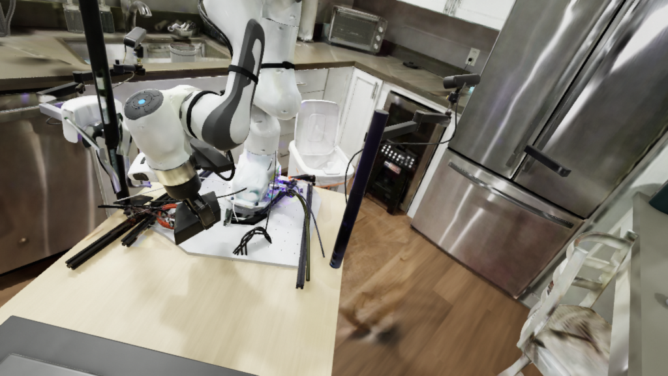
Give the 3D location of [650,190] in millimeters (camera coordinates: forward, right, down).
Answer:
(1473, 1462, 11)

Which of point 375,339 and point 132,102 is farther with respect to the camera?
point 375,339

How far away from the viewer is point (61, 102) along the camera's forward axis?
118.3 cm

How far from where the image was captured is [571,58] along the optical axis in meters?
1.482

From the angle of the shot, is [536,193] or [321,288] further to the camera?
[536,193]

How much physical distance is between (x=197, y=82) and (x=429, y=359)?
178.5 cm

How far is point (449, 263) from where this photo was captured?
2.191 metres

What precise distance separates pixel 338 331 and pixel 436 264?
89.0cm

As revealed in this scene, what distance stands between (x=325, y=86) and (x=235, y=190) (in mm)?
1486

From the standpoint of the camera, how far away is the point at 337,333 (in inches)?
62.66

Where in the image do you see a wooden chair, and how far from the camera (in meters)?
[564, 329], 1.078 meters

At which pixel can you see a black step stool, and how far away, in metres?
[390, 188], 2.439 metres

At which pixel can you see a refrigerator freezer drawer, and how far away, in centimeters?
[470, 228], 206.6 centimeters

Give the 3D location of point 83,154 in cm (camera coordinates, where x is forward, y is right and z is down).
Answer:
(136.0, -107.1, -14.3)

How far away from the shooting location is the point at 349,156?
2.727 meters

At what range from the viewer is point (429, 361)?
5.175 ft

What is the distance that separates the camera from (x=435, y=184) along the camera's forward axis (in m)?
2.142

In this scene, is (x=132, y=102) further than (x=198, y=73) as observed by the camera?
No

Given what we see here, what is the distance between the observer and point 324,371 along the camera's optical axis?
2.313 ft

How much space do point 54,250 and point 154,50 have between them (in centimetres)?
113.8
